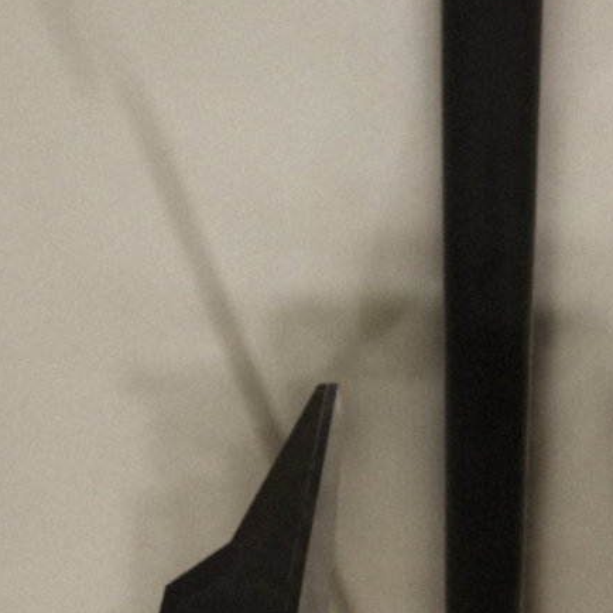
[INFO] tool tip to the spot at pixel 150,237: 4 centimetres
